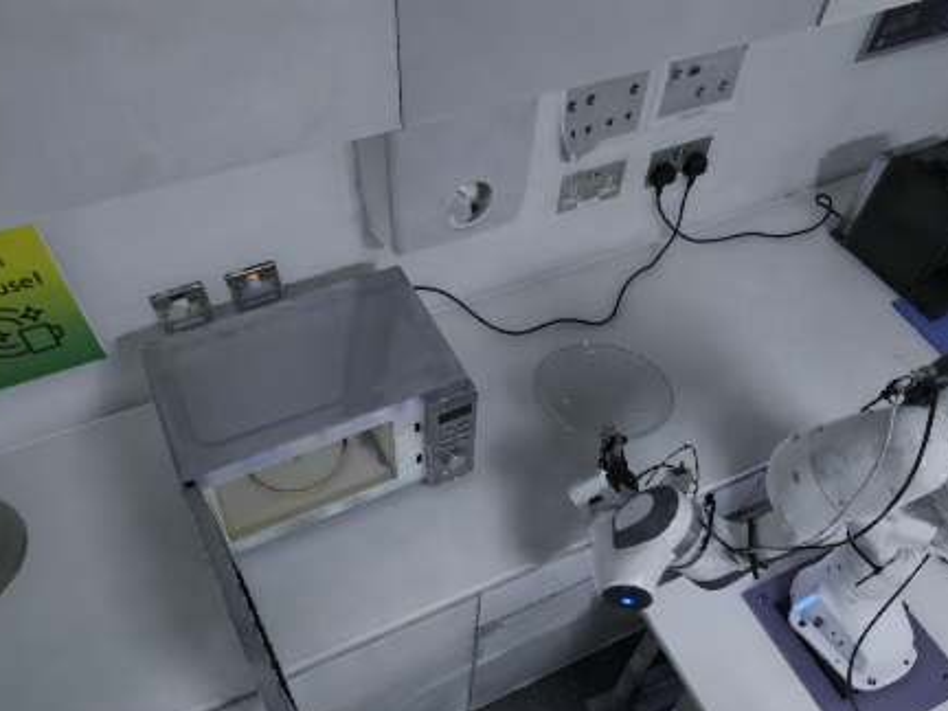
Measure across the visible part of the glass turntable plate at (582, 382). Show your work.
Actual size ~ 25.4 cm
Edge pixels: (533, 374), (673, 409)
Size in pixels = sqrt((673 - 533)**2 + (409 - 374)**2) = 144 px
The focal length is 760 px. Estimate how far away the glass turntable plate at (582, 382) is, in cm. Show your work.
Depth = focal length * actual size / size in pixels = 760 * 25.4 / 144 = 134.1 cm
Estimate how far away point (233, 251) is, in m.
1.231
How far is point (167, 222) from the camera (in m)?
1.140
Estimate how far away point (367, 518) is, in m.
1.285
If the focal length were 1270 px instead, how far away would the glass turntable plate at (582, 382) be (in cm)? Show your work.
Depth = focal length * actual size / size in pixels = 1270 * 25.4 / 144 = 224.0 cm
